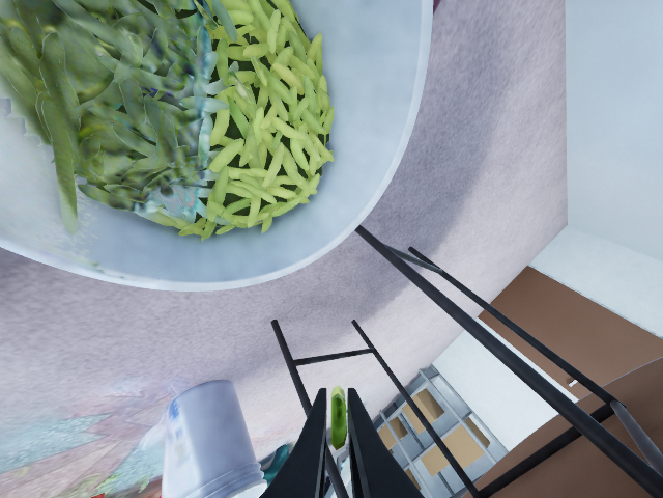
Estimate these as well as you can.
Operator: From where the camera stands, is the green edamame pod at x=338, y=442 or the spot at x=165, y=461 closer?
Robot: For the green edamame pod at x=338, y=442 versus the spot at x=165, y=461, closer to the camera is the green edamame pod at x=338, y=442.
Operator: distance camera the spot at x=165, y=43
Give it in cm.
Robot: Looking through the camera, the spot at x=165, y=43 is about 18.1 cm away.
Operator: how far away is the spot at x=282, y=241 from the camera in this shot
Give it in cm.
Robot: The distance from the camera to the spot at x=282, y=241 is 25.2 cm.
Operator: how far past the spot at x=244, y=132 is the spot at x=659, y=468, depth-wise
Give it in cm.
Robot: Subtracting the depth of the spot at x=244, y=132 from that of the spot at x=659, y=468 gives 8.7 cm.
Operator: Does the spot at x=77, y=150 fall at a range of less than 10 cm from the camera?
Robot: No
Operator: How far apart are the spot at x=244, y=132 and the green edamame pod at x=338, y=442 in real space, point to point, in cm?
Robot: The actual distance between the spot at x=244, y=132 and the green edamame pod at x=338, y=442 is close to 25.6 cm.
